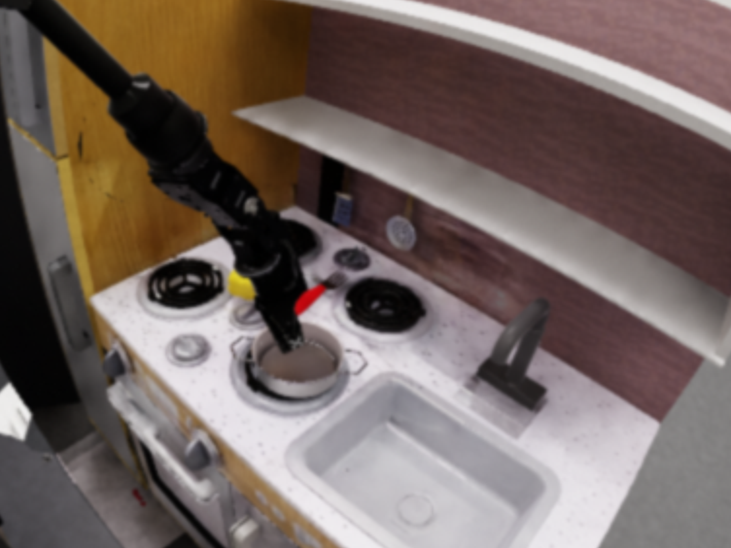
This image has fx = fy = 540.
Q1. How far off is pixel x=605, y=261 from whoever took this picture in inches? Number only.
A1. 19.4

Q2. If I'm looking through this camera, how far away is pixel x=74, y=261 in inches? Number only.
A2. 24.3

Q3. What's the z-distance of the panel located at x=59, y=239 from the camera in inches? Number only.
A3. 25.1

